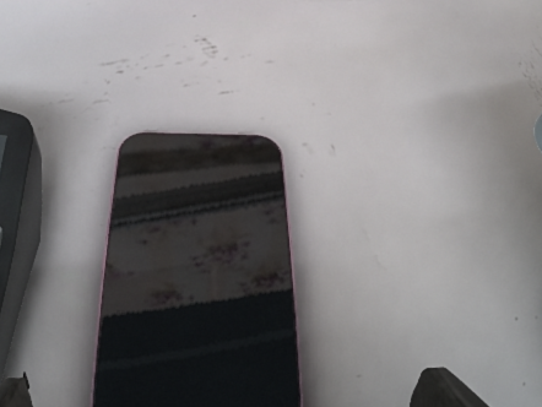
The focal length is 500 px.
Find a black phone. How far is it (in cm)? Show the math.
Location: (171, 299)
Edge pixels: (98, 315), (296, 315)
Size in the image = 296 - 98 = 198 px
Real size ≈ 7.1 cm
Distance = focal length × real size / size in the image = 500 × 7.1 / 198 = 17.9 cm
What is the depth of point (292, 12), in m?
0.285
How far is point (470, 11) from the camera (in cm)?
30.2
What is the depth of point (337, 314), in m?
0.179
